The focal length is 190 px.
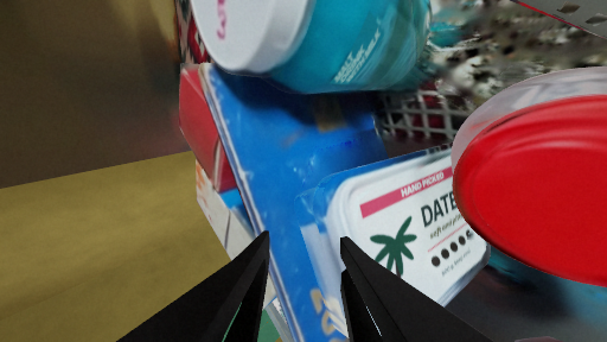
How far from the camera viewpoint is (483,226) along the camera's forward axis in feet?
0.314

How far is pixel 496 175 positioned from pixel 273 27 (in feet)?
0.373

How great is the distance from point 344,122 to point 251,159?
0.105m

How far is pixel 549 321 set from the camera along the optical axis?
0.166m

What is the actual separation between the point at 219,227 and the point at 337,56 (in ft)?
0.564

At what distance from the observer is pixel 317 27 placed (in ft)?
0.282

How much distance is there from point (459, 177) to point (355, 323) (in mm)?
85

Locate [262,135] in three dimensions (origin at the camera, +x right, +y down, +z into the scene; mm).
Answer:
(-26, -22, 122)

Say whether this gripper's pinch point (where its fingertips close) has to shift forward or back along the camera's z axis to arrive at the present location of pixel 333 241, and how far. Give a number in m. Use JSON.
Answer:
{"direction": "back", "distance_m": 0.018}

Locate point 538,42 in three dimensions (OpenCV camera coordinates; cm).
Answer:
(15.9, -8.7, 12.9)

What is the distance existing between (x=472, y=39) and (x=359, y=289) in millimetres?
202

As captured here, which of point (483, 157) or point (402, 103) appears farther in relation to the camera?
point (402, 103)

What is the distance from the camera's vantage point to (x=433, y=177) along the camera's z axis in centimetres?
13.5

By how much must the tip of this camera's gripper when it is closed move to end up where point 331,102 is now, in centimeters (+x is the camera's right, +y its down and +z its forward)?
(2.6, -10.2, 6.4)

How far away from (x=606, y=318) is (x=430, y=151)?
18.4 cm

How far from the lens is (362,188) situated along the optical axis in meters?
0.103

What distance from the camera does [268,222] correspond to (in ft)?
0.367

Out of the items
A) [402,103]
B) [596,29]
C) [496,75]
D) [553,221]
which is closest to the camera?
[553,221]

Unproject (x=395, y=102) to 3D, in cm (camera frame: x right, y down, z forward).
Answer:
(9.7, -7.2, 20.3)

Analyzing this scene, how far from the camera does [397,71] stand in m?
0.165

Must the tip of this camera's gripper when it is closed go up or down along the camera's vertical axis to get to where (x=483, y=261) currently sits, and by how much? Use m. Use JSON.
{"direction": "down", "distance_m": 0.038}

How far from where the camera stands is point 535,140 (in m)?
0.075

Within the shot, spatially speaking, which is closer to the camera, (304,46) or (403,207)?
(304,46)

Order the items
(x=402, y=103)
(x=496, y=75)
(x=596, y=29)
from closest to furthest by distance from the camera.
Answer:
1. (x=596, y=29)
2. (x=496, y=75)
3. (x=402, y=103)

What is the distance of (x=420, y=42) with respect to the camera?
0.155m

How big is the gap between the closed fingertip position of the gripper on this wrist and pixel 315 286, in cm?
3.8

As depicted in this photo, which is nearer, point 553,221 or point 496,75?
point 553,221
